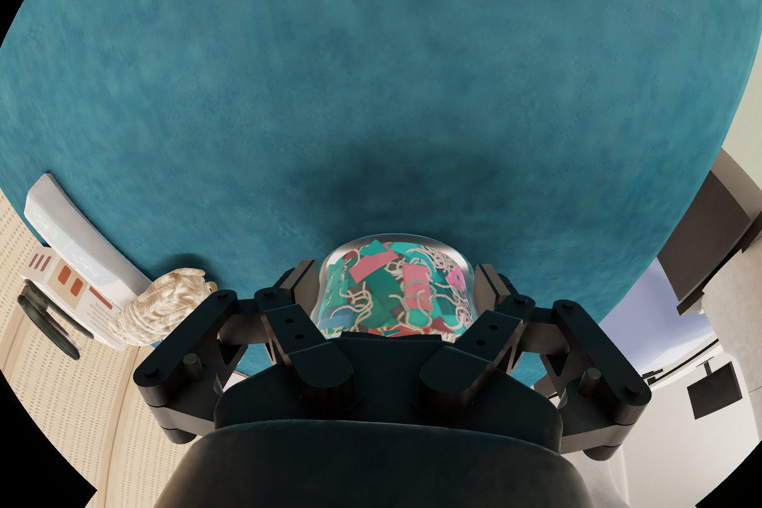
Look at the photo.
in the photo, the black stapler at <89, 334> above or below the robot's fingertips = Below.
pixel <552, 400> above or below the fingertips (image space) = Below.
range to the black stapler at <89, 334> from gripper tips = 443 mm.
